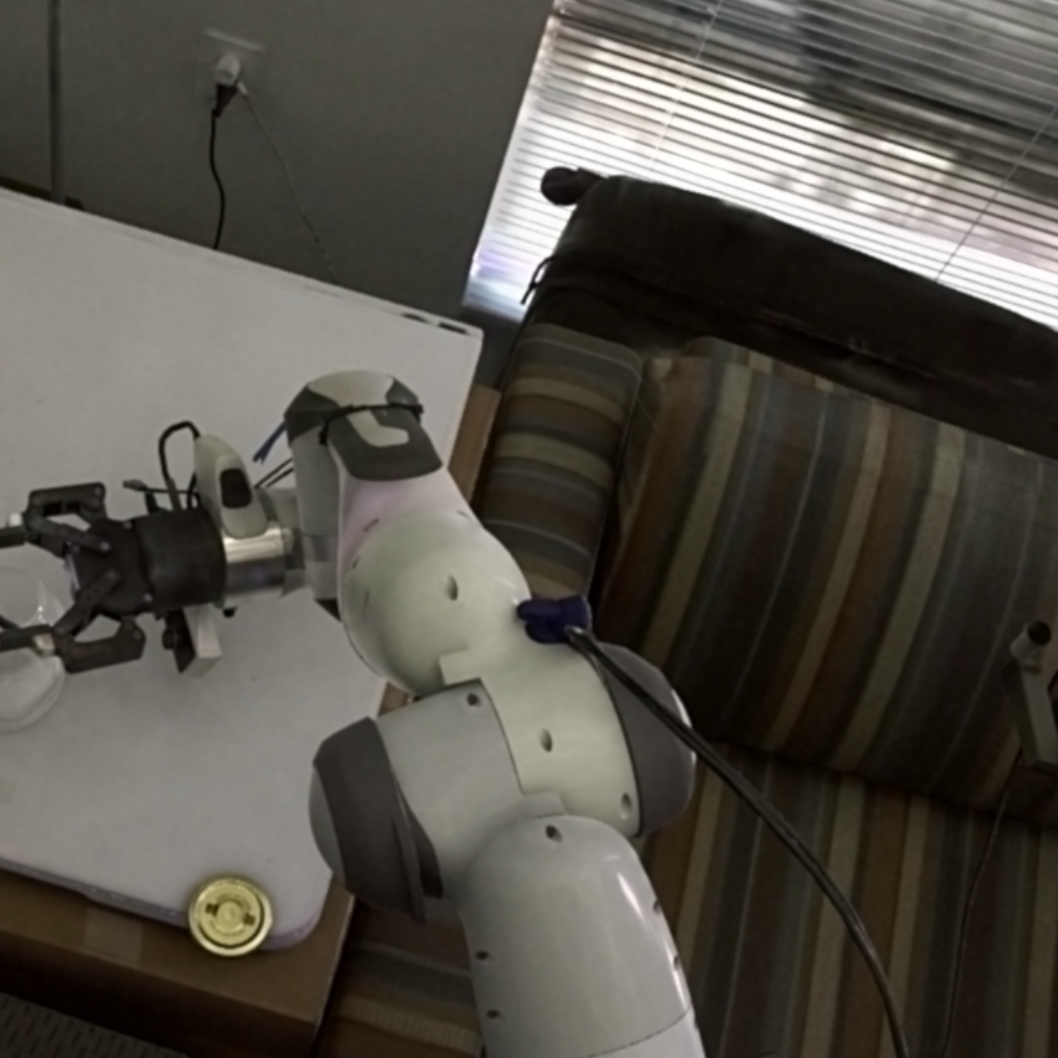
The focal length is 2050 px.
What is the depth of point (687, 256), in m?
2.280
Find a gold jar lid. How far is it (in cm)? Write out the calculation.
Pixel: (222, 926)
Opposite edges: (228, 874), (228, 959)
Size in pixels = 959 - 874 = 85 px
Physical size ~ 6.6 cm
Depth = focal length * physical size / size in pixels = 2050 * 6.6 / 85 = 159.2 cm
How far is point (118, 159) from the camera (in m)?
2.505
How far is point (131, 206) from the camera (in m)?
2.580
